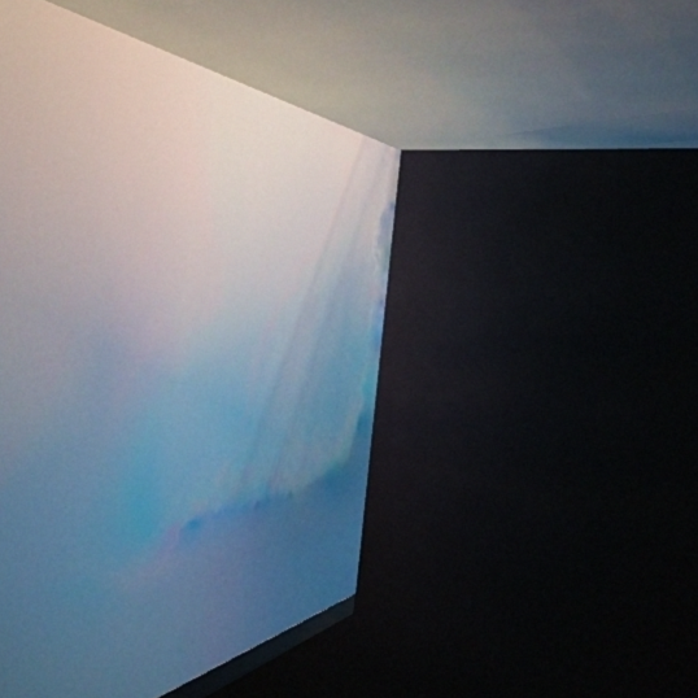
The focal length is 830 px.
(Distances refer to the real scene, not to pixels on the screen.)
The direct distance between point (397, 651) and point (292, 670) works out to four centimetres.
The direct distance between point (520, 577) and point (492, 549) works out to one centimetre.
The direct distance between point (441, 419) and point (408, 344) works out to two centimetres.
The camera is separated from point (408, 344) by twenty-two centimetres.
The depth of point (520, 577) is twenty-one centimetres.
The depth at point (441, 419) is twenty-two centimetres.
